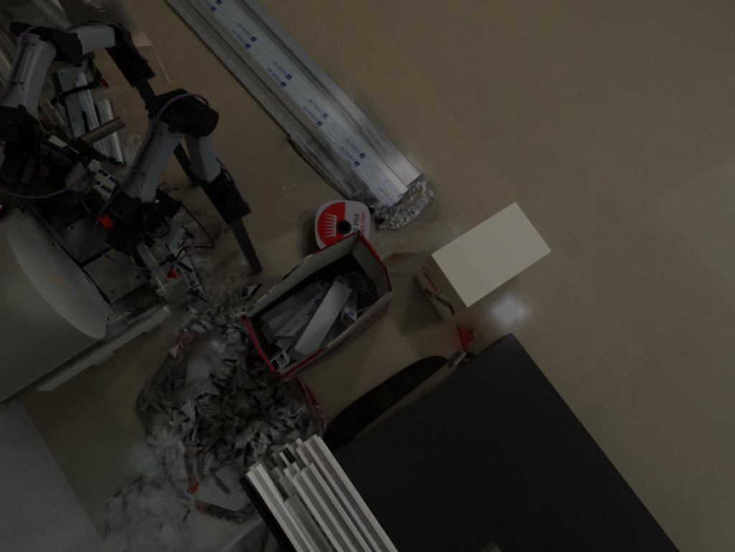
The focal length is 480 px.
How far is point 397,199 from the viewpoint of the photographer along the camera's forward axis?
95.47 inches

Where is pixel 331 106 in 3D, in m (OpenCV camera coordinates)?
(-0.191, -0.892, 2.519)

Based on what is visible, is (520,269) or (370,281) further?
(370,281)

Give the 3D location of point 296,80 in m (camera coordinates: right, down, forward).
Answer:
(-0.376, -1.039, 2.535)

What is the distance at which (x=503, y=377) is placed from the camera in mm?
2189

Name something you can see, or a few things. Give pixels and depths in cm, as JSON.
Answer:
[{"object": "cardboard box", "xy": [461, 273], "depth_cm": 201.8}, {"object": "dark elongated strip", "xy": [370, 403], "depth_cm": 210.4}]

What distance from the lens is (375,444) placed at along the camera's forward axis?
2058mm

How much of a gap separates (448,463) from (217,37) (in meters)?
2.424

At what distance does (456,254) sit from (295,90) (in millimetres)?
1258

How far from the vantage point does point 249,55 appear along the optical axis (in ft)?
8.310

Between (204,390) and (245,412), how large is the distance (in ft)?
0.650

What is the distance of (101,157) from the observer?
2321mm

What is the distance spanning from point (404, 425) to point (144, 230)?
4.742ft

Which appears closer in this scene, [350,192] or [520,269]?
[520,269]

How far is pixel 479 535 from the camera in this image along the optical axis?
2.016 meters

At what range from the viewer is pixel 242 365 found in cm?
213.8

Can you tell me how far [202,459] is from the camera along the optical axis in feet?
6.487

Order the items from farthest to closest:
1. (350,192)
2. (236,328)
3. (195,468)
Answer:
(350,192) > (236,328) > (195,468)
